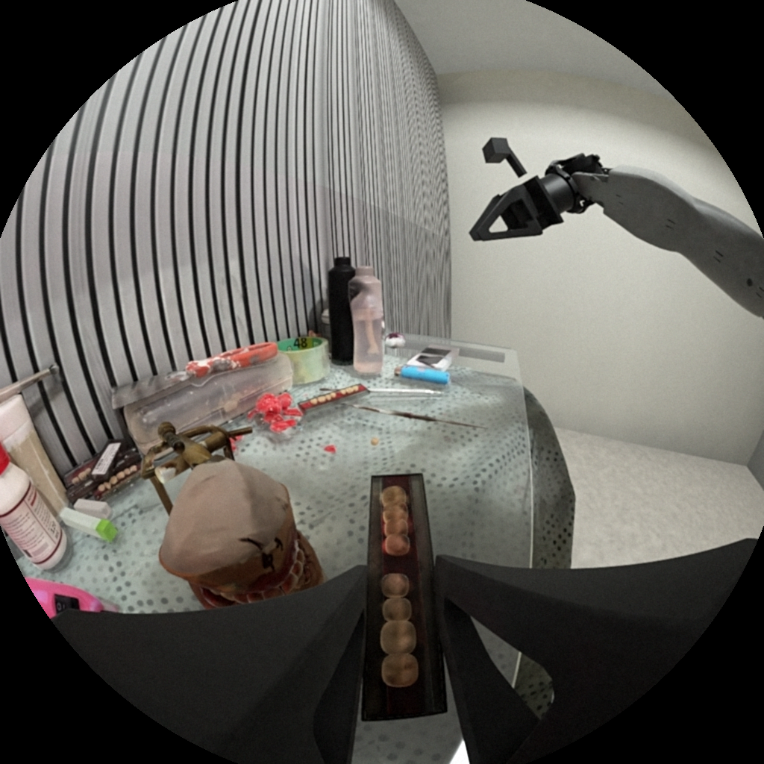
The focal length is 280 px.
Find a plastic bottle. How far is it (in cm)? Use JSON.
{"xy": [363, 289], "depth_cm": 36.0}
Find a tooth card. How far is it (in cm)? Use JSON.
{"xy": [395, 607], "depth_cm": 5.8}
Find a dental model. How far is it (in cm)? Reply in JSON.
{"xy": [223, 552], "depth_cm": 7.1}
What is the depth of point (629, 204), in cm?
20.5
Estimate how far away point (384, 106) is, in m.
0.605
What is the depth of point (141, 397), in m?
0.188
